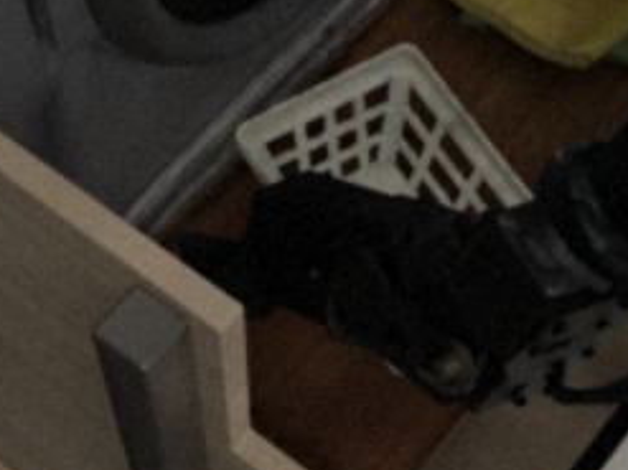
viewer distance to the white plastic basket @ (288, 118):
66 cm
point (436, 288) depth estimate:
45 cm
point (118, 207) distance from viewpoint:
64 cm
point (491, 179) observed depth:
65 cm
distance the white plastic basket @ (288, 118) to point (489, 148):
10 cm
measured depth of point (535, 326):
36 cm
